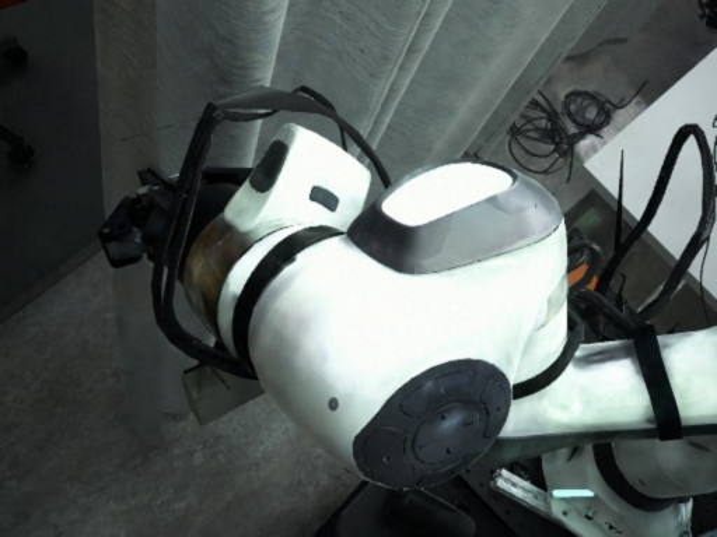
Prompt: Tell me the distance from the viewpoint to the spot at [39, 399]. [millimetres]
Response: 1603

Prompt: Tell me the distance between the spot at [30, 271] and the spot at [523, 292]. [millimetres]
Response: 1690

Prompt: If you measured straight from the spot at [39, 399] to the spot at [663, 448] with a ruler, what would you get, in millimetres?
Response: 1420

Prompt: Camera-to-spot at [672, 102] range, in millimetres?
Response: 1503

